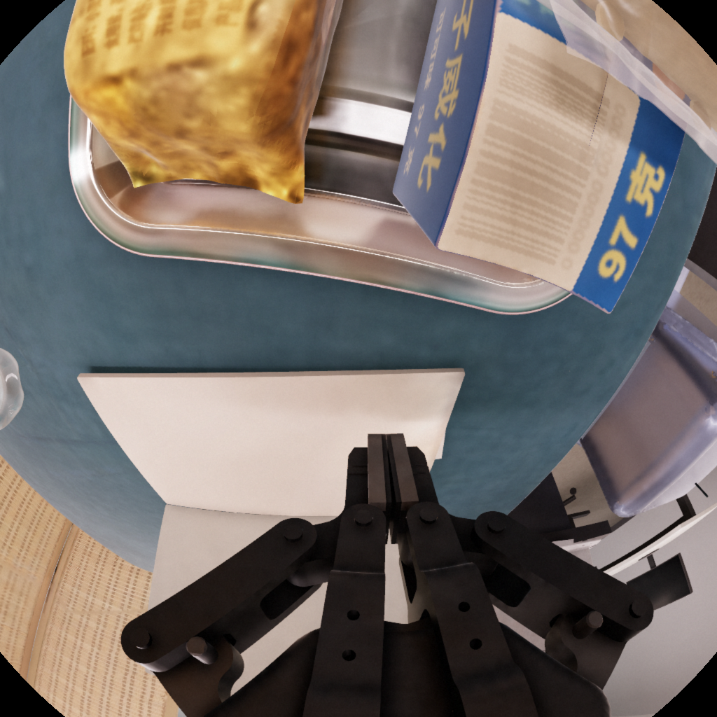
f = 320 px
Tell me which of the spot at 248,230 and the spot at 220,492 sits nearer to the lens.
spot at 248,230

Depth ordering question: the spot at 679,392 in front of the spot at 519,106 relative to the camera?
nope

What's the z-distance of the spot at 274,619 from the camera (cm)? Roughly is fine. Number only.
6

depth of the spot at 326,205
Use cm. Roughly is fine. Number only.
9

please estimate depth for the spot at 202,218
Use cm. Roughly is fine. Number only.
8

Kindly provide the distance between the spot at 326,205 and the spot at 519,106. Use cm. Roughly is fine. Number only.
7

